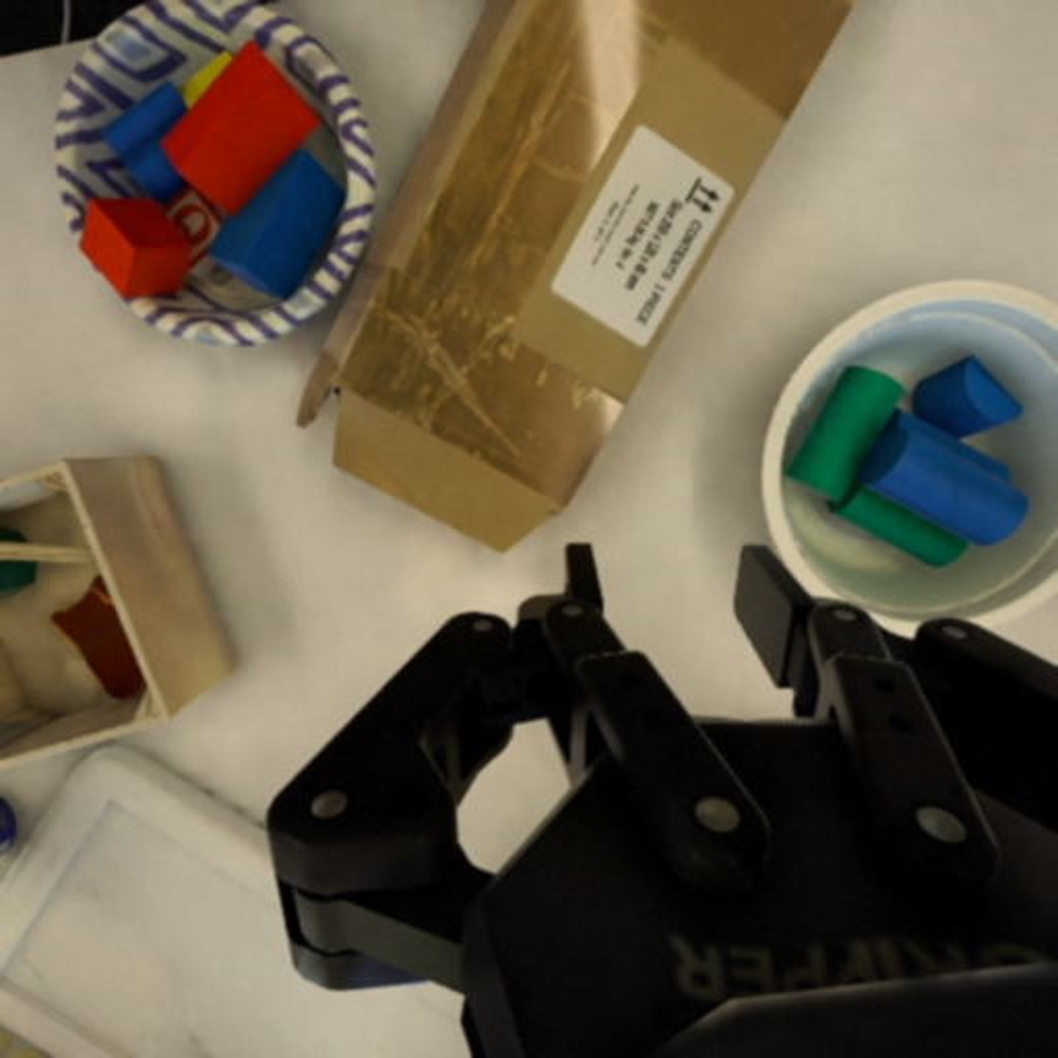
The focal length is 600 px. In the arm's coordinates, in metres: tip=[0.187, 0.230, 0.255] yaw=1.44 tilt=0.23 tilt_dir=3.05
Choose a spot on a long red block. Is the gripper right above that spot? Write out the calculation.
Long red block: at (234, 147)
Where the gripper would land: (610, 506)
Error right in the image ≈ -0.170 m
Error up in the image ≈ 0.160 m
Image right, in the arm's axes = (cos(yaw), sin(yaw)) = (cos(1.44), sin(1.44)) = (0.130, 0.991)
Image up, in the arm's axes = (-sin(yaw), cos(yaw)) = (-0.991, 0.130)
Move = error right · image right + error up · image up = -0.170 · (0.130, 0.991) + 0.160 · (-0.991, 0.130) = (-0.181, -0.148) m
Target = tip + move = (0.187, 0.230) + (-0.181, -0.148) = (0.006, 0.082) m
Length of the move = √((-0.181)² + (-0.148)²) = 0.234 m
Lined up (within 0.02 m)? 0.234 ≥ 0.02, so no
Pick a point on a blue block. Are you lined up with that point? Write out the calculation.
Blue block: at (963, 393)
Where the gripper would land: (610, 506)
Error right in the image ≈ 0.158 m
Error up in the image ≈ 0.058 m
Image right, in the arm's axes = (cos(yaw), sin(yaw)) = (cos(1.44), sin(1.44)) = (0.130, 0.991)
Image up, in the arm's axes = (-sin(yaw), cos(yaw)) = (-0.991, 0.130)
Move = error right · image right + error up · image up = 0.158 · (0.130, 0.991) + 0.058 · (-0.991, 0.130) = (-0.037, 0.164) m
Target = tip + move = (0.187, 0.230) + (-0.037, 0.164) = (0.150, 0.394) m
Length of the move = √((-0.037)² + 0.164²) = 0.168 m
Lined up (within 0.02 m)? 0.168 ≥ 0.02, so no
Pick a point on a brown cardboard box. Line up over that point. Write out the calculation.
Brown cardboard box: at (461, 302)
Where the gripper would land: (610, 506)
Error right in the image ≈ -0.072 m
Error up in the image ≈ 0.095 m
Image right, in the arm's axes = (cos(yaw), sin(yaw)) = (cos(1.44), sin(1.44)) = (0.130, 0.991)
Image up, in the arm's axes = (-sin(yaw), cos(yaw)) = (-0.991, 0.130)
Move = error right · image right + error up · image up = -0.072 · (0.130, 0.991) + 0.095 · (-0.991, 0.130) = (-0.104, -0.059) m
Target = tip + move = (0.187, 0.230) + (-0.104, -0.059) = (0.083, 0.171) m
Length of the move = √((-0.104)² + (-0.059)²) = 0.120 m
Lined up already (within 0.02 m)? 0.120 ≥ 0.02, so no
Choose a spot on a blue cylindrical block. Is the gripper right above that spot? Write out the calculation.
Blue cylindrical block: at (959, 482)
Where the gripper would land: (610, 506)
Error right in the image ≈ 0.143 m
Error up in the image ≈ 0.019 m
Image right, in the arm's axes = (cos(yaw), sin(yaw)) = (cos(1.44), sin(1.44)) = (0.130, 0.991)
Image up, in the arm's axes = (-sin(yaw), cos(yaw)) = (-0.991, 0.130)
Move = error right · image right + error up · image up = 0.143 · (0.130, 0.991) + 0.019 · (-0.991, 0.130) = (0.000, 0.144) m
Target = tip + move = (0.187, 0.230) + (0.000, 0.144) = (0.187, 0.374) m
Length of the move = √(0.000² + 0.144²) = 0.144 m
Lined up (within 0.02 m)? 0.144 ≥ 0.02, so no
